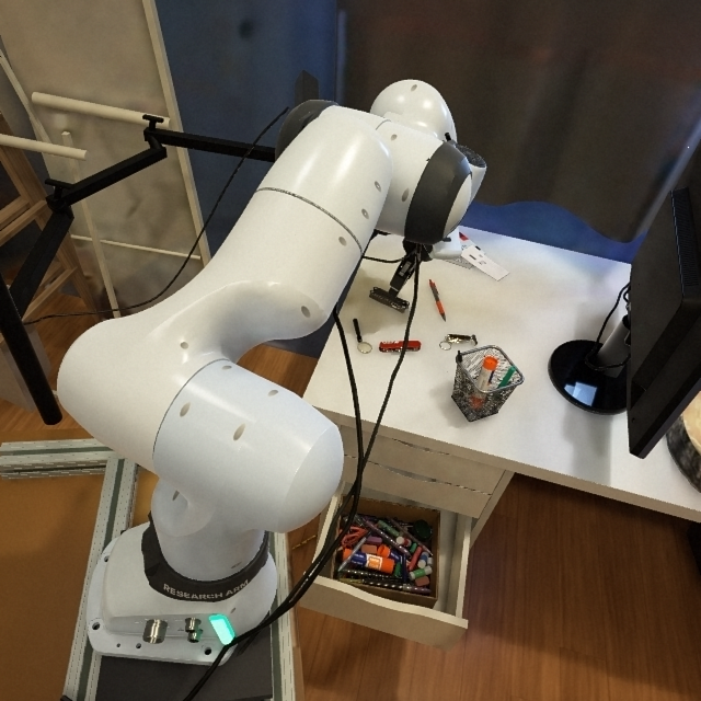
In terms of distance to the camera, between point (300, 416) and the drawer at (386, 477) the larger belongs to the drawer at (386, 477).
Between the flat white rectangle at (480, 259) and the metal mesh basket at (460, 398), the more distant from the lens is the flat white rectangle.
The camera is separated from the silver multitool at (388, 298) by 126.5 centimeters.
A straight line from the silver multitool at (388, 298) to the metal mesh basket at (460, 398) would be 31.9 centimeters long.
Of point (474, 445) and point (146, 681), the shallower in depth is point (146, 681).
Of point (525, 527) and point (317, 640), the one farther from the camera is point (525, 527).
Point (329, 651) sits 141.4 centimeters from the camera.
